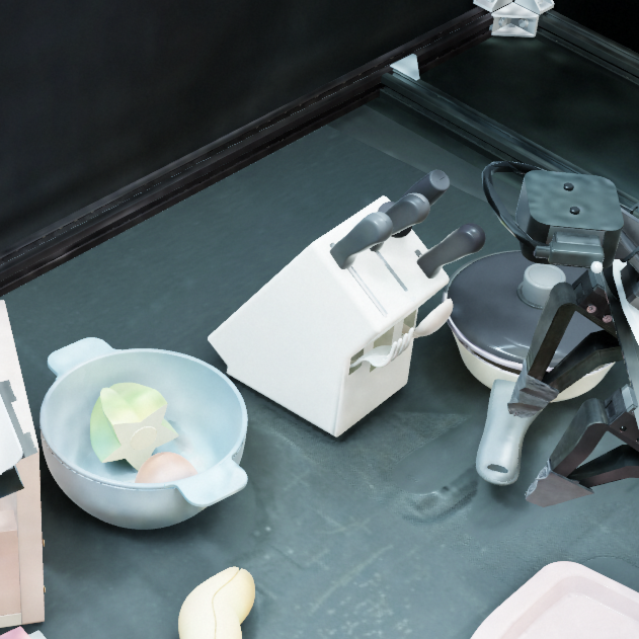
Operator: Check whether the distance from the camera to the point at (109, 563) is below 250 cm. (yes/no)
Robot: yes
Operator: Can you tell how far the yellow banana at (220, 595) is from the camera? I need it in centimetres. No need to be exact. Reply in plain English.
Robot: The distance between the camera and the yellow banana at (220, 595) comes out to 107 cm.
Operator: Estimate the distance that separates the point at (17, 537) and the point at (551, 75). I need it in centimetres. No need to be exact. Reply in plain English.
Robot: A string stretched from the point at (17, 537) to the point at (551, 75) would measure 71 cm.
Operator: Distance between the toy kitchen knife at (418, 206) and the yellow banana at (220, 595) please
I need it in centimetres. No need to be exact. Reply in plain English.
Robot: A string stretched from the toy kitchen knife at (418, 206) to the yellow banana at (220, 595) would measure 25 cm.
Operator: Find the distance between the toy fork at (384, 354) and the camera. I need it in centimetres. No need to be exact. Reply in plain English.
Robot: The camera is separated from the toy fork at (384, 354) by 118 cm.
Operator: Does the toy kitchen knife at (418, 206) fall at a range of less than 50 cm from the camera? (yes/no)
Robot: no
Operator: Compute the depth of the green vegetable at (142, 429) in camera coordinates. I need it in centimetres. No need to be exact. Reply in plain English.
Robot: From the lens, the green vegetable at (142, 429) is about 116 cm away.
